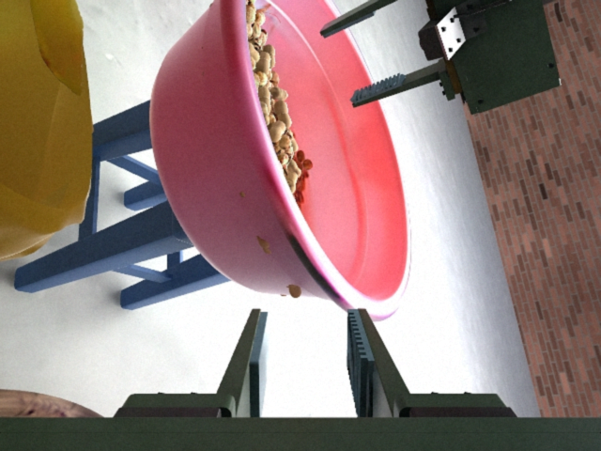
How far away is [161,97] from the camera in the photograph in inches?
17.90

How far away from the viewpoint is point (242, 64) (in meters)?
0.361

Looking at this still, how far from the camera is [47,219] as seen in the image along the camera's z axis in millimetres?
370

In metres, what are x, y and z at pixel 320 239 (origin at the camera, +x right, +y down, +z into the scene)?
(0.027, 0.019, 0.680)

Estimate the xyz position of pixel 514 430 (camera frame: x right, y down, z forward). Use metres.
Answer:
(0.043, 0.041, 0.100)

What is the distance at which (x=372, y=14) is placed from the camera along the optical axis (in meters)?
0.404

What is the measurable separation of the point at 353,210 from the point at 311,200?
0.064m

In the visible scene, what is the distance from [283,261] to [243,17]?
19.8 centimetres

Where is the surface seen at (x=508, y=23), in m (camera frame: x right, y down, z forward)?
(0.157, -0.152, 0.377)

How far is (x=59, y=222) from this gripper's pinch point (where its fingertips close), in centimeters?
26.4

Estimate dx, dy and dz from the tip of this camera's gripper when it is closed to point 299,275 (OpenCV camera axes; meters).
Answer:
(-0.005, -0.001, 0.242)

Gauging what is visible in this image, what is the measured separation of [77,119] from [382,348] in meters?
0.420

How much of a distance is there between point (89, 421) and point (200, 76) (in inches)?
13.92

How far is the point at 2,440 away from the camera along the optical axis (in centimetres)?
9.7

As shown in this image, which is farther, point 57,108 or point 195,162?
point 57,108

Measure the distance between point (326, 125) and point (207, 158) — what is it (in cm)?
33.3

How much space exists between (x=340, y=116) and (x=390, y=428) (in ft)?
2.096

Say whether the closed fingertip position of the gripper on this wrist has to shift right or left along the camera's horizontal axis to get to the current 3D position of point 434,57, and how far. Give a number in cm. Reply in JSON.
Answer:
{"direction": "right", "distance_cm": 9.7}

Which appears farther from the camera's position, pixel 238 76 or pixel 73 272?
pixel 73 272

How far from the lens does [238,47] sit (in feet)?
1.193

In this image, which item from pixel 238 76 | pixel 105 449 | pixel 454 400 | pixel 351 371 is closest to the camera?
pixel 105 449

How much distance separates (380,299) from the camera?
49.7 centimetres

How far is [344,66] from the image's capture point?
67.6cm

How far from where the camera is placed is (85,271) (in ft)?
1.927

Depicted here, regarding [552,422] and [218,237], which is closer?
[552,422]

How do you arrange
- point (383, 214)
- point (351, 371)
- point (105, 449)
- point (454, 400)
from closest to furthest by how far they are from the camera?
point (105, 449) < point (454, 400) < point (351, 371) < point (383, 214)

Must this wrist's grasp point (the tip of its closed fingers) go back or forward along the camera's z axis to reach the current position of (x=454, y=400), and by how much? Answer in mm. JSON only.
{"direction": "back", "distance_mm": 83}
